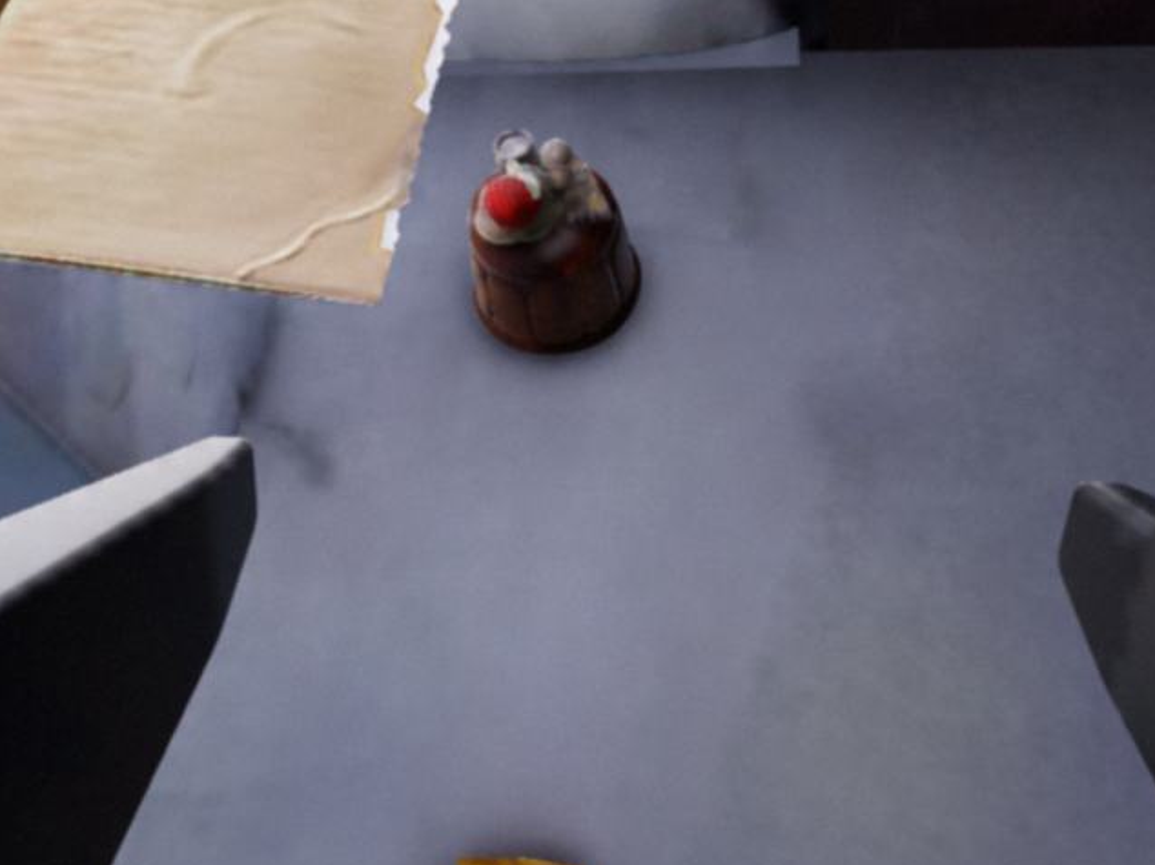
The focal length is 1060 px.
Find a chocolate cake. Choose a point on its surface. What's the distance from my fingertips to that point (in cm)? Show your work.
Where the fingertips would meet: pixel (653, 507), depth ≈ 11.4 cm
Chocolate cake: pixel (558, 252), depth ≈ 34.6 cm
Forward = object depth - fingertip depth = 34.6 - 11.4 = 23.2 cm
Right of the fingertips ≈ -0.2 cm
Down from the fingertips ≈ -5.2 cm
Straight-line distance = sqrt(forward^2 + right^2 + down^2) = sqrt(23.2^2 + (-0.2)^2 + (-5.2)^2) = 23.8 cm
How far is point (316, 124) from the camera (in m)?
0.243
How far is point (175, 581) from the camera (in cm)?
9.5
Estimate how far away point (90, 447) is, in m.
0.293
